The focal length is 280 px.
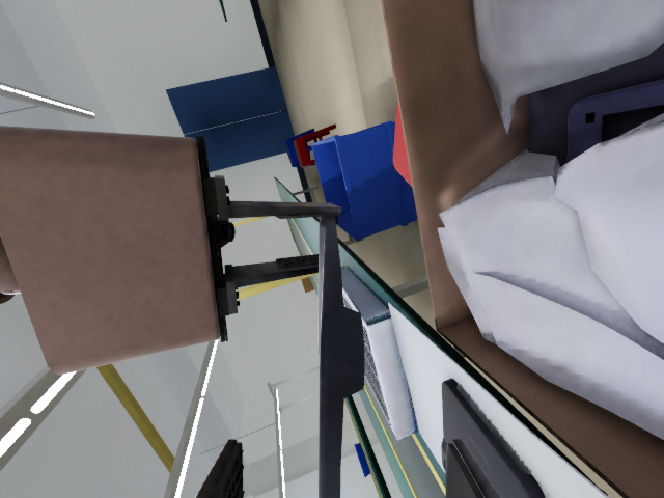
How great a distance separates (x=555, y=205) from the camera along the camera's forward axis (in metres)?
0.24

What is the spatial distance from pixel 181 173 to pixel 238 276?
0.265ft

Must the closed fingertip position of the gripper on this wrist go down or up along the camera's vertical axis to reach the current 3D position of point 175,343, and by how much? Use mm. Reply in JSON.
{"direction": "up", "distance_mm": 25}

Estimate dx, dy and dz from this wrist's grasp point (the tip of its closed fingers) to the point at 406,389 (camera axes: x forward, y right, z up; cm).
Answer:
(41.4, 13.7, -17.8)

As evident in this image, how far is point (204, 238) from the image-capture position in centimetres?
17.8

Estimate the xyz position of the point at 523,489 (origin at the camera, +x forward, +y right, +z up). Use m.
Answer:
(0.227, 0.158, -0.198)

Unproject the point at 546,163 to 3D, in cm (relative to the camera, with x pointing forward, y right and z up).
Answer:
(27.8, 21.7, 8.6)

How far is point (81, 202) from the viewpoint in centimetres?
14.8

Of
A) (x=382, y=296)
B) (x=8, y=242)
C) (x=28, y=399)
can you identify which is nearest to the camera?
(x=8, y=242)

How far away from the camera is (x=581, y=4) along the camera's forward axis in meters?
0.21

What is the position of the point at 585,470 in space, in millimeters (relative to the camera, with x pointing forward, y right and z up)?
(1111, 1023, -893)

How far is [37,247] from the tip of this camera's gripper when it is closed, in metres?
0.19

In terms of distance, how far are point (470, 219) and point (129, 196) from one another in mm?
285

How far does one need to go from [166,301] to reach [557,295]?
31.5cm

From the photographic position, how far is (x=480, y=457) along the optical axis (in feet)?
0.94

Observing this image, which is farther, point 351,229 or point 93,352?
point 351,229

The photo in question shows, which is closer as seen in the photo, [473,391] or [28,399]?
[473,391]

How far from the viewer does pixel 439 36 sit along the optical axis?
291mm

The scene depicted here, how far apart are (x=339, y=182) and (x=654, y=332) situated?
68.06 inches

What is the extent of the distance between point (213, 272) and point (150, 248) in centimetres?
4.2

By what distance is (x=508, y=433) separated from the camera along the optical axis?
0.803 ft

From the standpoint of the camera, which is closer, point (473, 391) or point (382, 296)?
point (473, 391)

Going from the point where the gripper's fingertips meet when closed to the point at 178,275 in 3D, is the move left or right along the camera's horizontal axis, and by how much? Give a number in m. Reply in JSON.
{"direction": "left", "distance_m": 0.104}

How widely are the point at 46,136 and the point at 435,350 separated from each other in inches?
15.34

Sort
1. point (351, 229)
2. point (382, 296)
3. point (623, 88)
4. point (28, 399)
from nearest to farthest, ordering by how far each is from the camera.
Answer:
point (623, 88) < point (382, 296) < point (28, 399) < point (351, 229)

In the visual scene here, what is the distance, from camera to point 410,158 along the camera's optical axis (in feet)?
1.03

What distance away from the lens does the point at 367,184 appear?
128.5 cm
